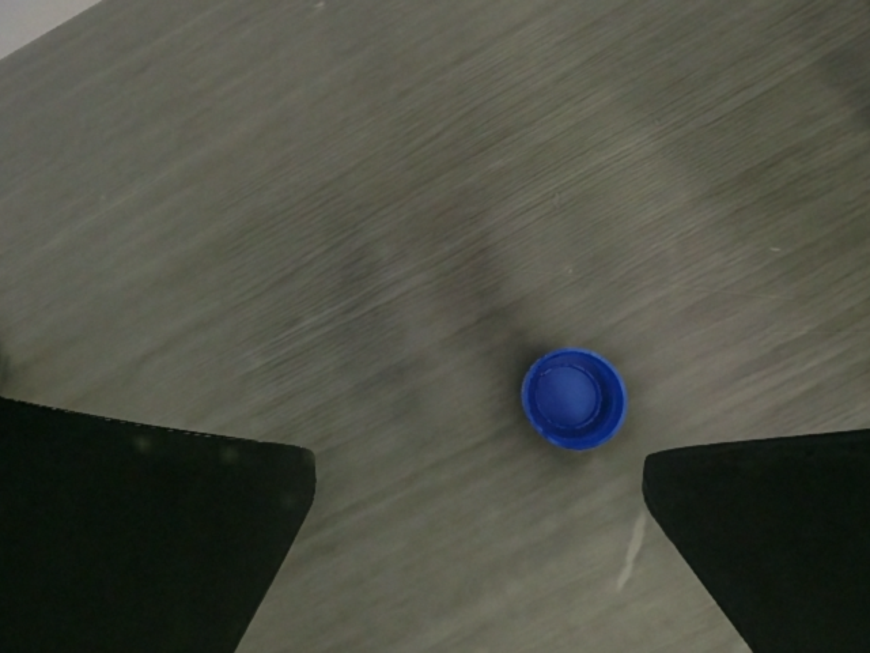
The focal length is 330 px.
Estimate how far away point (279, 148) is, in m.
0.143
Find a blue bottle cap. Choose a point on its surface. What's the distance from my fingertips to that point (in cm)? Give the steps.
Where the fingertips would meet: pixel (479, 441), depth ≈ 8.3 cm
Blue bottle cap: pixel (571, 403), depth ≈ 11.3 cm
Forward = object depth - fingertip depth = 11.3 - 8.3 = 3.0 cm
Right of the fingertips ≈ 3.4 cm
Down from the fingertips ≈ -0.2 cm
Distance = √(forward² + right² + down²) = √(3.0² + 3.4² + (-0.2)²) = 4.5 cm
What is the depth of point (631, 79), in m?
0.130
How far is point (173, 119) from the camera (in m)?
0.152
